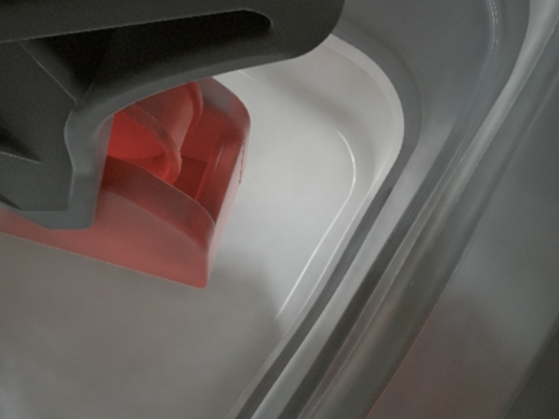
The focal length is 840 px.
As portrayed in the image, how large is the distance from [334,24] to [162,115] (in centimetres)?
9.2

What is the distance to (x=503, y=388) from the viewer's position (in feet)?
0.232

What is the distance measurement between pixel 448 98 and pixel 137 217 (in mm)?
79

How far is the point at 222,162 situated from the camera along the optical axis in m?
0.180

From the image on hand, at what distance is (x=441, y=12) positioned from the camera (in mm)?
203

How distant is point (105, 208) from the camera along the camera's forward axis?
0.166m

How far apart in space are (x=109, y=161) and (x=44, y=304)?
70 mm

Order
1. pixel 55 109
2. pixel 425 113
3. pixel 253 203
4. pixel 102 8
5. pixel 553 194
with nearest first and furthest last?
1. pixel 102 8
2. pixel 553 194
3. pixel 55 109
4. pixel 425 113
5. pixel 253 203

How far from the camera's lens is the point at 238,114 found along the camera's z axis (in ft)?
0.594

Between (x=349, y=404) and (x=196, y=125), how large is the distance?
0.295ft

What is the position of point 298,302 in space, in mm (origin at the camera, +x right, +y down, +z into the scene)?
(5, 25, 224)

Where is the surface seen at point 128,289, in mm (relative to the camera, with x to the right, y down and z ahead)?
(-39, 21, 221)

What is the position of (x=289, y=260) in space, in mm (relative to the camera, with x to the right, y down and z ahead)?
(3, 14, 231)

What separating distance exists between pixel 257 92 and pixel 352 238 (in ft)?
0.227

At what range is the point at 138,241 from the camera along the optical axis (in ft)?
0.580

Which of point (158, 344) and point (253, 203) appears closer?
point (158, 344)

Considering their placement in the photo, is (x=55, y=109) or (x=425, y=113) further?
(x=425, y=113)

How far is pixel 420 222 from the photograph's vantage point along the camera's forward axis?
0.511ft

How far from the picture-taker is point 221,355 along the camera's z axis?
21.7 centimetres

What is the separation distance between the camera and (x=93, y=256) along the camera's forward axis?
0.629 ft

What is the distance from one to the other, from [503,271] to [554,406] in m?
0.028

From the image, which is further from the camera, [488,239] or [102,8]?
[488,239]

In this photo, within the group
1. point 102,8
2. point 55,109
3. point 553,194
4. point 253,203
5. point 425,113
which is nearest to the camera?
point 102,8
